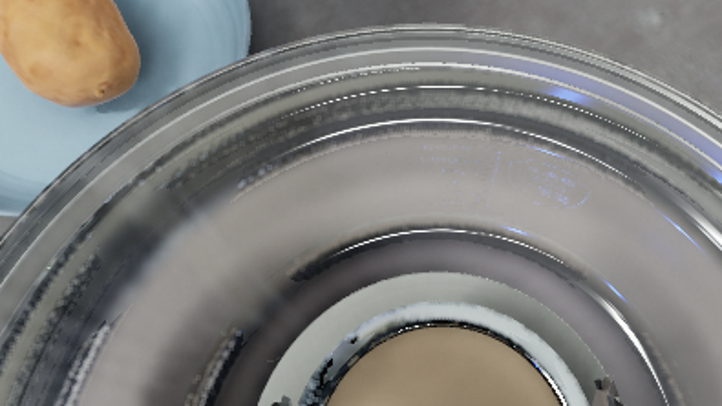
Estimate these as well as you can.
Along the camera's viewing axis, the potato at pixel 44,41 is 314 millimeters out.
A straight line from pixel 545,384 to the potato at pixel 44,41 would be 304 millimeters long.
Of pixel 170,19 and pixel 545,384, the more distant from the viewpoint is pixel 170,19.
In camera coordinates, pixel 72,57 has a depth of 315 millimeters.
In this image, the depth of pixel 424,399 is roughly 88 millimeters.
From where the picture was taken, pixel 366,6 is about 374 millimeters away.
